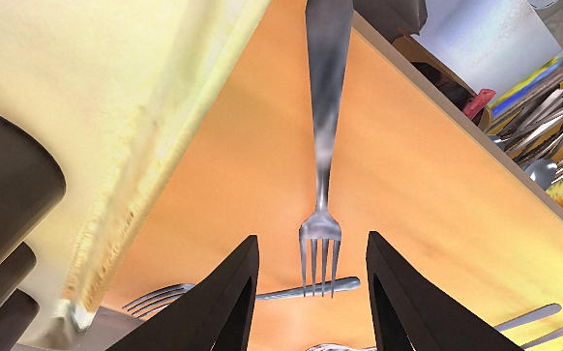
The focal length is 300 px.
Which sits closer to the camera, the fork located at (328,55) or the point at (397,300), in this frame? Should be the point at (397,300).
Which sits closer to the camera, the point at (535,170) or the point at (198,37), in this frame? Should be the point at (198,37).
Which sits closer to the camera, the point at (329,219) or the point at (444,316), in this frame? Should be the point at (444,316).
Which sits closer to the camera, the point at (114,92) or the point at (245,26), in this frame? Should be the point at (245,26).
